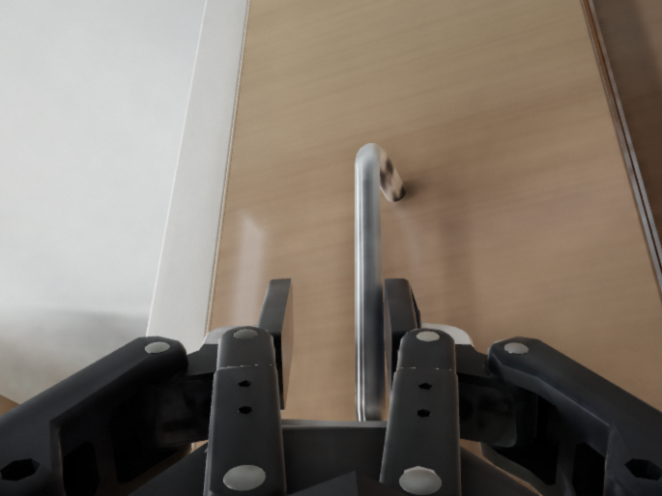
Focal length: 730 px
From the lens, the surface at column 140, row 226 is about 0.70 m away.
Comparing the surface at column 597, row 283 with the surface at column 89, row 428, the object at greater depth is the surface at column 597, row 283.
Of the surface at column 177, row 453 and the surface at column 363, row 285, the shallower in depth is the surface at column 177, row 453.
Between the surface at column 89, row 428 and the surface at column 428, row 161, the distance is 0.16 m.
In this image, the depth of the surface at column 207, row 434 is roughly 0.16 m.
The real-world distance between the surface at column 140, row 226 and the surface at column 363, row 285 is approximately 0.53 m.
